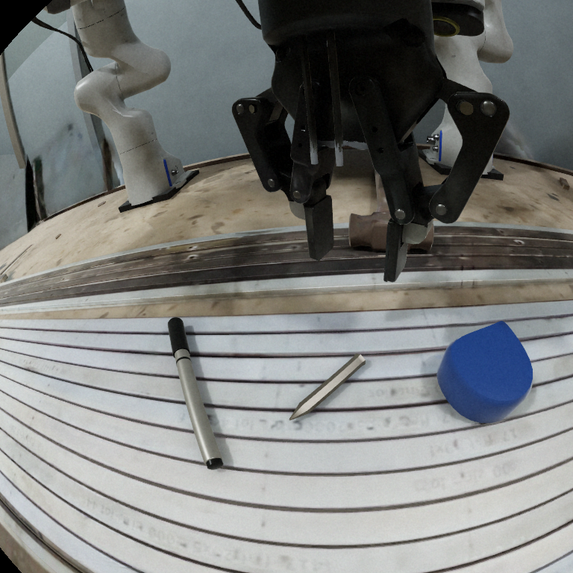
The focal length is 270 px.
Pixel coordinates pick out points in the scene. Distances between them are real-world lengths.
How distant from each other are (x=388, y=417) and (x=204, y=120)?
3.366 feet

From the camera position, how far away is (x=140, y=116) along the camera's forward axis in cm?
50.7

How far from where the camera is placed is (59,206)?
1.116 metres

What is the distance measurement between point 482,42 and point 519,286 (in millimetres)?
528

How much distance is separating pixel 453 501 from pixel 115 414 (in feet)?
0.804

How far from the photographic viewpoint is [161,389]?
0.631ft

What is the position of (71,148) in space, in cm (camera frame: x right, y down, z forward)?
(-102.1, -65.5, 90.6)

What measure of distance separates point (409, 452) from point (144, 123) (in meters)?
0.755

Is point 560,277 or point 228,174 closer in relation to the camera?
point 560,277

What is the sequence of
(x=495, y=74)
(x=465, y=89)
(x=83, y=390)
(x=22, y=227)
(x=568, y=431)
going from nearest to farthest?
(x=465, y=89), (x=568, y=431), (x=83, y=390), (x=495, y=74), (x=22, y=227)

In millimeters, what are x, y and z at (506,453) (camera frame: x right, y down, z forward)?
(132, 101, 105)

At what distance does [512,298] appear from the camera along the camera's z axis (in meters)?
0.208

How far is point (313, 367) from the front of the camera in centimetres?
18.9

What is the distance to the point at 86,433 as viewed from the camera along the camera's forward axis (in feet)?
0.534

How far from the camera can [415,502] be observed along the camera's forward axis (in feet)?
0.340

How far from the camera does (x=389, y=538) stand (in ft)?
0.302

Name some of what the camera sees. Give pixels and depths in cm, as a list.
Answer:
- blue teardrop-shaped block (479, 371): 12.5 cm
- off-white slat (538, 486): 8.1 cm
- dark bar (178, 278): 30.6 cm
